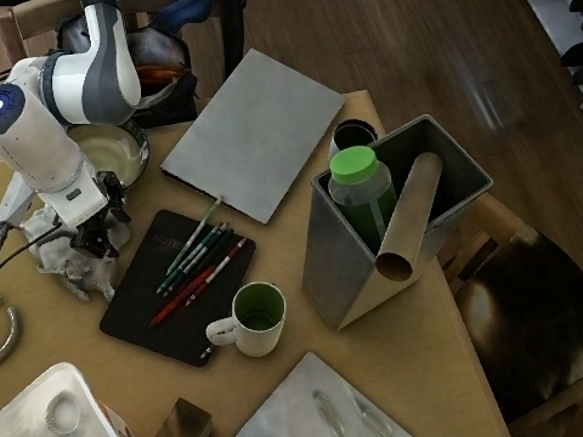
The span of the silver laptop at x=271, y=124 from edge to edge is 0.23 meters.
From the viewpoint of this photo, the silver laptop at x=271, y=124 is 1.37 meters away.
The white mug at x=262, y=327 and the silver laptop at x=271, y=124 sit about 0.42 meters from each other.
